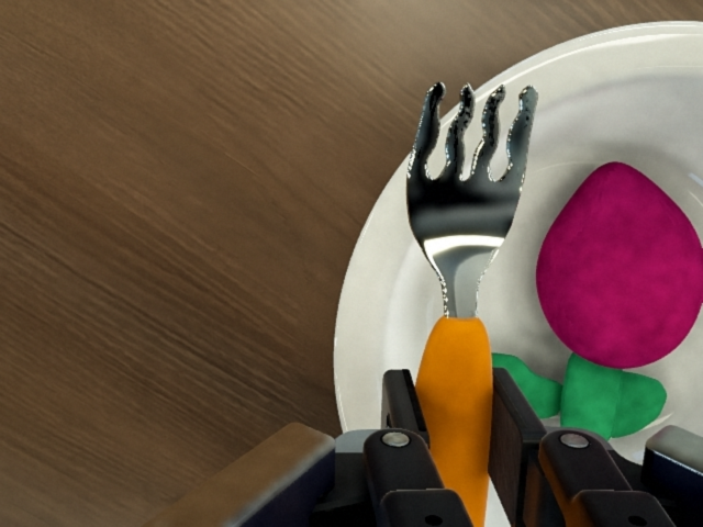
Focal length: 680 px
Q: Estimate how far from the lens the orange-handled fork at (476, 214) is. In cm, please. Round it.
A: about 15 centimetres
Q: Measure how far the spot at pixel (446, 57) and the orange-handled fork at (476, 214) are from each other. In cm, please. Round it.
A: about 13 centimetres
Q: the depth at the plush beet at (627, 246) in cm? Round it.
A: about 24 centimetres
Q: How far is the spot at pixel (371, 30) from me, looking through this camera in cm? Round it.
A: about 26 centimetres
Q: Depth of the spot at pixel (434, 8) from the viewer in cm? Round it.
A: about 26 centimetres
